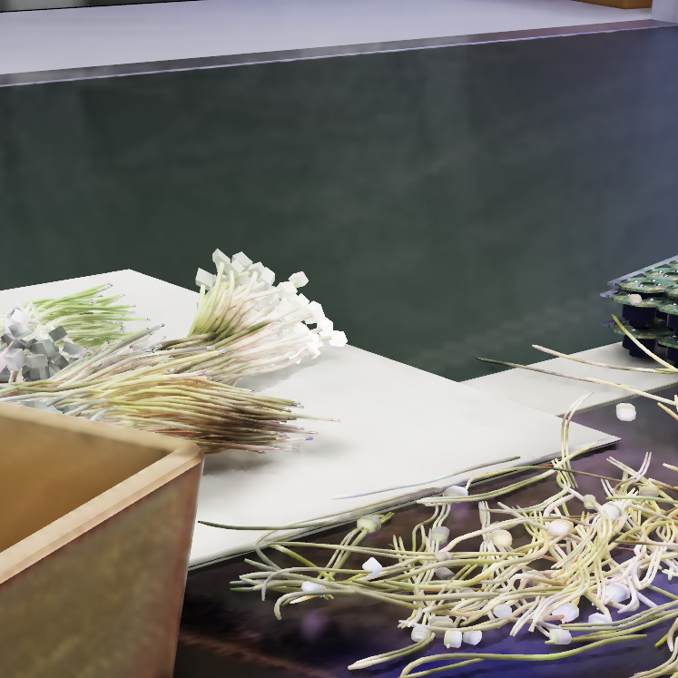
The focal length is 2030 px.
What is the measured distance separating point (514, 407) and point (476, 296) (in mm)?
149

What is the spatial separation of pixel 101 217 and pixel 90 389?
356 mm

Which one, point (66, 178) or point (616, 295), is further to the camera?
point (66, 178)

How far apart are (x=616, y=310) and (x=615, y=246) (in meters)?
0.111

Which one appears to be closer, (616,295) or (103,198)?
(616,295)

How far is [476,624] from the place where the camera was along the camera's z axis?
488mm

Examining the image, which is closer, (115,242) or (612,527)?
(612,527)

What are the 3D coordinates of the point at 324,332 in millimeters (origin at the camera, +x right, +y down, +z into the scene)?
(-5, -2, 701)

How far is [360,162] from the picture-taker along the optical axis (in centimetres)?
105.3

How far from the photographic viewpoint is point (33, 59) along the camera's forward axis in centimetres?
134.0

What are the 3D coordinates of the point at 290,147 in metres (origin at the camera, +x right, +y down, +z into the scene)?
(-0.026, -0.102, 1.083)

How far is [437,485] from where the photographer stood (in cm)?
58.5

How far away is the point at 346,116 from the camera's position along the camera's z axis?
1.182 meters

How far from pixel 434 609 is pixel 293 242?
39.9 centimetres

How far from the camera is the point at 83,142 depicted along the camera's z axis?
1067 mm

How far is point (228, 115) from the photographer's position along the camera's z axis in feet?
3.826

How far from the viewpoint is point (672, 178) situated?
1052 millimetres
